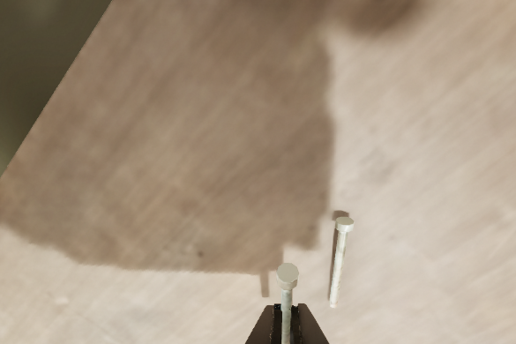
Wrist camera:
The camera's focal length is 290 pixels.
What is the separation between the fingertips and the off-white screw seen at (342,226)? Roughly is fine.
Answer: about 4 centimeters
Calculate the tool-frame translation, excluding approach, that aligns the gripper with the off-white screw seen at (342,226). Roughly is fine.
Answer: 2 centimeters to the right / 3 centimeters up
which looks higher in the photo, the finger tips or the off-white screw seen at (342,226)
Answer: the off-white screw seen at (342,226)
